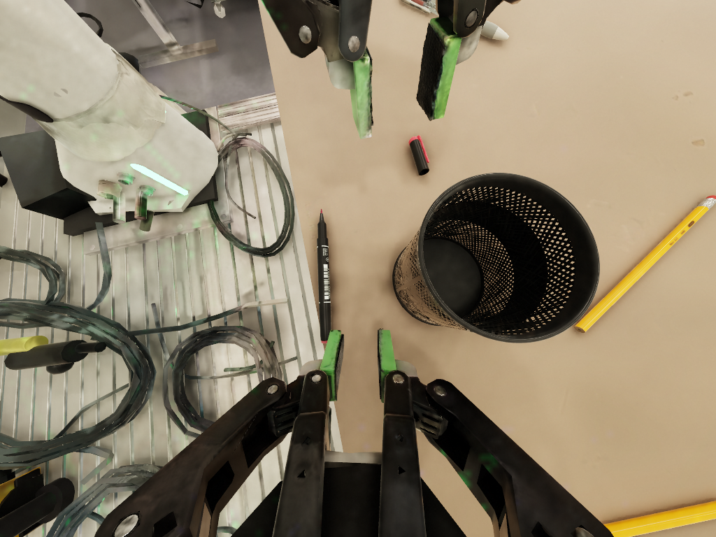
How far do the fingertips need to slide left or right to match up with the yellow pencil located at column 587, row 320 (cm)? right 19.0 cm
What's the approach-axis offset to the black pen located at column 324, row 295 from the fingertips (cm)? approximately 4.4 cm
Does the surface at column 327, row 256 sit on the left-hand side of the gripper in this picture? yes
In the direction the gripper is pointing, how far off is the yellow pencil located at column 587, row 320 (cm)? approximately 3.8 cm
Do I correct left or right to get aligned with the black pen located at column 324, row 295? left
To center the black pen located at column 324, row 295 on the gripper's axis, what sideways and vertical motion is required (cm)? left 3.2 cm / up 1.5 cm
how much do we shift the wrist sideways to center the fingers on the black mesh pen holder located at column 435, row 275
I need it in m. right 0.067 m
